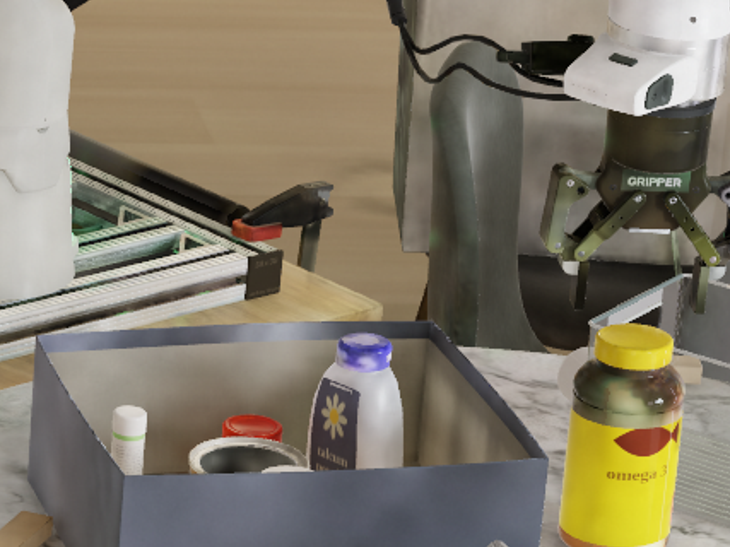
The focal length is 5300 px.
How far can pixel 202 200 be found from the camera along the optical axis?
4.48m

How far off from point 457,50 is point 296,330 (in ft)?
2.84

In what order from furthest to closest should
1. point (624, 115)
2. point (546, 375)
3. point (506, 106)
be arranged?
point (506, 106) > point (546, 375) > point (624, 115)

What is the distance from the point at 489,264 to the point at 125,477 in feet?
4.19

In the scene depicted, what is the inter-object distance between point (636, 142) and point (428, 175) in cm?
144.6

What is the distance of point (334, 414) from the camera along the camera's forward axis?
12.539ft

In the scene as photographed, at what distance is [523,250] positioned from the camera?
5.21 metres

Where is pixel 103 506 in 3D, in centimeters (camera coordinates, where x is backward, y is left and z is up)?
(-365.5, 18.0, -16.0)

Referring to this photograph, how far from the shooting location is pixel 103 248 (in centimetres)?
433.1

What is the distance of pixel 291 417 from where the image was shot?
12.890 feet

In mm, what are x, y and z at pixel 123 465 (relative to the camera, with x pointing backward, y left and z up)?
(-3759, 170, -136)

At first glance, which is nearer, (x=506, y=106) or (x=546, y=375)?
(x=546, y=375)

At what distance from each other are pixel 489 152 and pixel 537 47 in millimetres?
1000

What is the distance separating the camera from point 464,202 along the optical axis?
14.791 feet

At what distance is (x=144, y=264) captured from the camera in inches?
169.50

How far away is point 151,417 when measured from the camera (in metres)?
3.89

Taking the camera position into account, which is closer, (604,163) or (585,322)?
(604,163)
